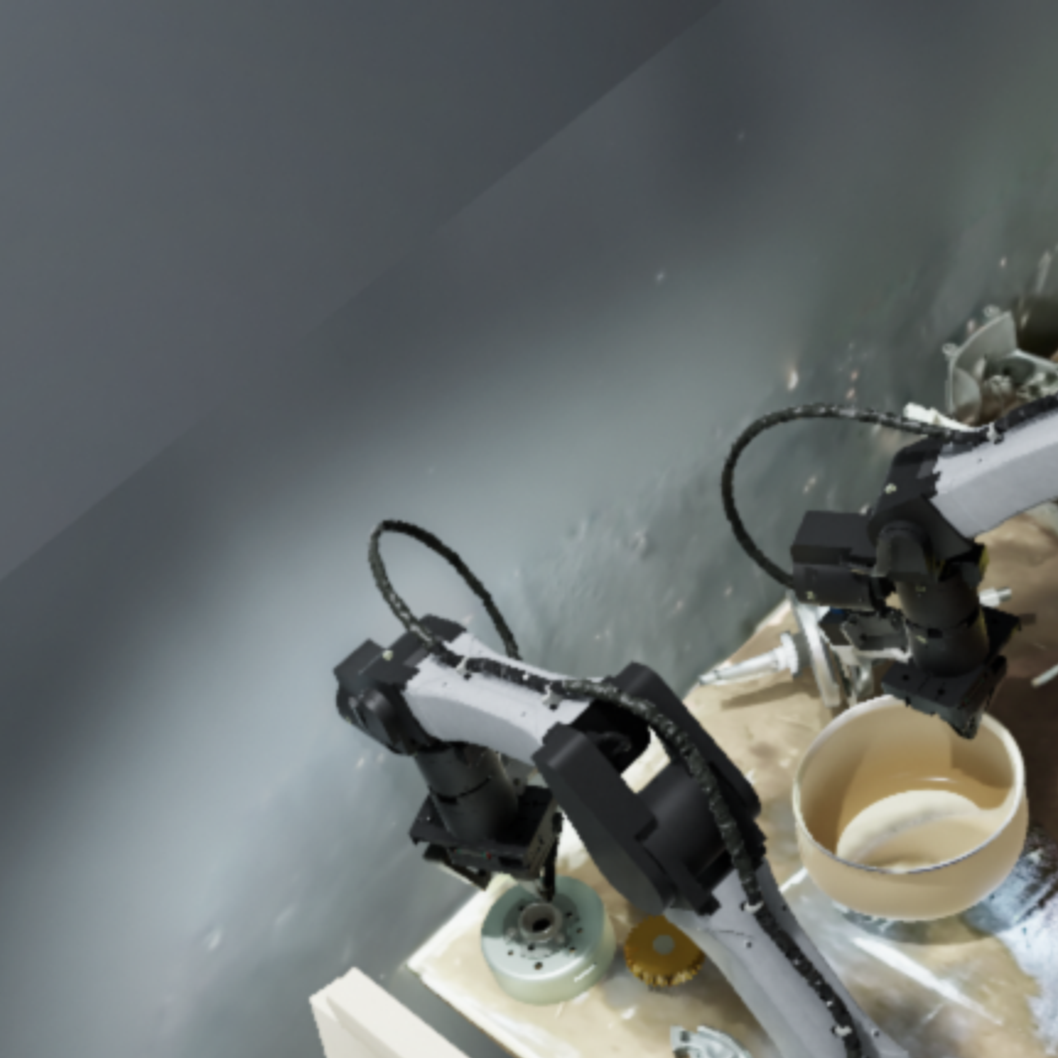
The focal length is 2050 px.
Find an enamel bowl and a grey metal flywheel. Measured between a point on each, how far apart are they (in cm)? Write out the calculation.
Enamel bowl: at (894, 845), depth: about 161.9 cm
Grey metal flywheel: at (526, 921), depth: about 164.5 cm
Difference in the image plane: about 29.7 cm
Depth difference = 164.5 - 161.9 = 2.6 cm
Straight-line distance = sqrt(difference in the image plane^2 + depth difference^2) = sqrt(29.7^2 + 2.6^2) = 29.8 cm
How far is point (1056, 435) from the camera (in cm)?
132.3
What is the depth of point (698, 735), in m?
1.24
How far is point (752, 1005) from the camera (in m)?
1.29
